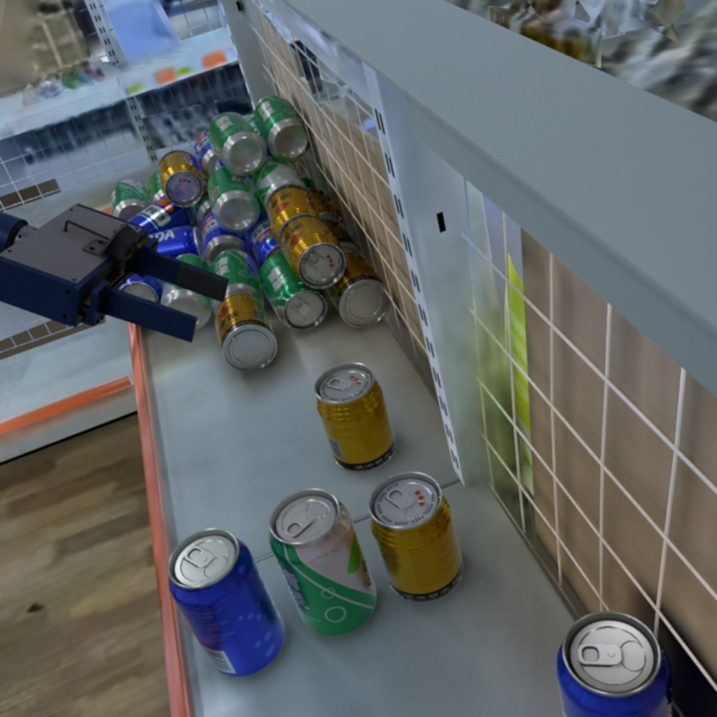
The true width of the gold can @ (257, 339) is 64 mm.
The real width of the green can @ (325, 555) is roughly 64 mm.
From the lens, the blue can @ (227, 594) is about 597 mm away.
Relative to the camera, the green can @ (325, 555) sits at a depth of 605 mm.
The actual length of the blue can @ (227, 594) is close to 122 mm.
The estimated depth of the gold can @ (257, 339) from the camera is 971 mm.
The breadth of the blue can @ (227, 594) is about 64 mm.
